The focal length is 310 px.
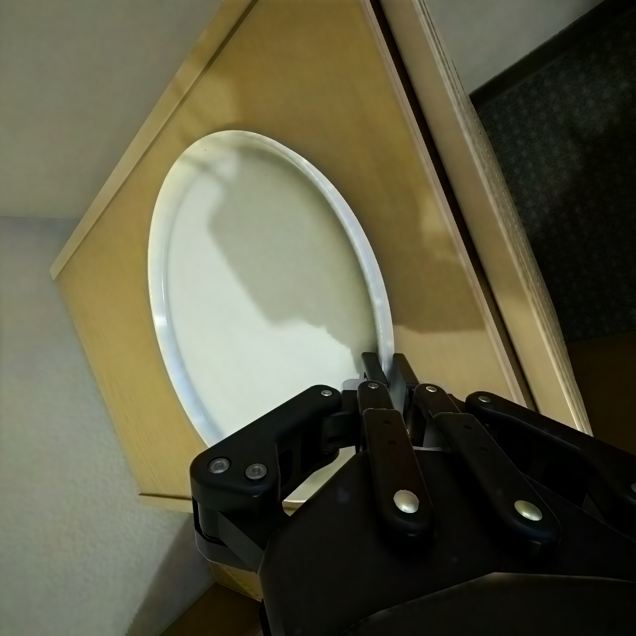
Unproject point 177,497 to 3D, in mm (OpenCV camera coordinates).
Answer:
(-185, 238, 416)

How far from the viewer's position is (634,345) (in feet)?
1.831

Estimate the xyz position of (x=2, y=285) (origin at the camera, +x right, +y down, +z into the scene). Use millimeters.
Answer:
(-470, -49, 469)

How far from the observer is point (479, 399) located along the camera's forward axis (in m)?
0.114

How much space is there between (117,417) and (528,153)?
97.0 centimetres

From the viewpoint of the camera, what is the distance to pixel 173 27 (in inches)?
12.54

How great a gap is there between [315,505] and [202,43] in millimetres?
297

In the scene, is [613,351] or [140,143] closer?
[140,143]

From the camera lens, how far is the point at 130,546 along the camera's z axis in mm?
493

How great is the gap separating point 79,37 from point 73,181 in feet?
0.789

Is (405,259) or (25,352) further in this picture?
(25,352)

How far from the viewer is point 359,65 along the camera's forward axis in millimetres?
175

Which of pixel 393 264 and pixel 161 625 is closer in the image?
pixel 393 264

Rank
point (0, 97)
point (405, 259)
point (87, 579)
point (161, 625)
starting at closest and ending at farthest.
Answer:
point (405, 259)
point (0, 97)
point (87, 579)
point (161, 625)

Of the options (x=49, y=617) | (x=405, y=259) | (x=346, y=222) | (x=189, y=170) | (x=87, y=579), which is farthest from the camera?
(x=87, y=579)

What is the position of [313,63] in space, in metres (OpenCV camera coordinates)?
(-0.002, -0.153, 0.188)

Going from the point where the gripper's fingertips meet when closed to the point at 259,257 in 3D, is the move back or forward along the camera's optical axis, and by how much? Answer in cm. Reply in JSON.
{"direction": "forward", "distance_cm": 4.7}

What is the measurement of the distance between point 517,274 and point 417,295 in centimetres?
5.9

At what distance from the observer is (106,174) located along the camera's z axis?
0.489m

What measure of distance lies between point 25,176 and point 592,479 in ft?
2.084

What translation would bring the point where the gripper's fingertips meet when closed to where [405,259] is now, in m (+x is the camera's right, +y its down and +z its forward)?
(0.017, -0.062, 0.016)

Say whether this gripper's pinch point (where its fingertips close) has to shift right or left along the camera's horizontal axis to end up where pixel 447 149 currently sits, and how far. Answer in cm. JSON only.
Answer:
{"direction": "right", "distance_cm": 4.4}

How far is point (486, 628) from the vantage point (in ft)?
0.101

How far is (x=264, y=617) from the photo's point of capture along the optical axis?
0.064 meters

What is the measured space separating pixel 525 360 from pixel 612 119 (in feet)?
2.516

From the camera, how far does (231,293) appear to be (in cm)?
24.5

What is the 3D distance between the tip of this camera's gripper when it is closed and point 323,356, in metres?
0.040
